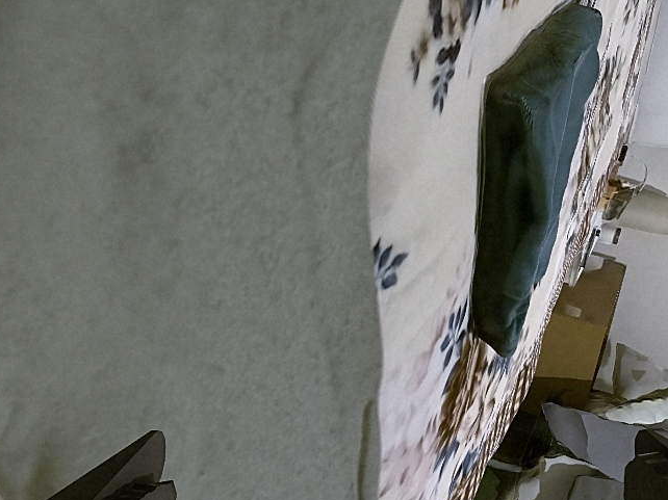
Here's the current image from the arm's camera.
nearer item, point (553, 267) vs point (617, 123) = Point (553, 267)
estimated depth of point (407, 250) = 44.5 centimetres
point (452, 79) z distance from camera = 41.1 centimetres
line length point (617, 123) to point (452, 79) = 128.3 centimetres
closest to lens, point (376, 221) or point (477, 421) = Point (376, 221)
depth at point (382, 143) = 37.3 centimetres
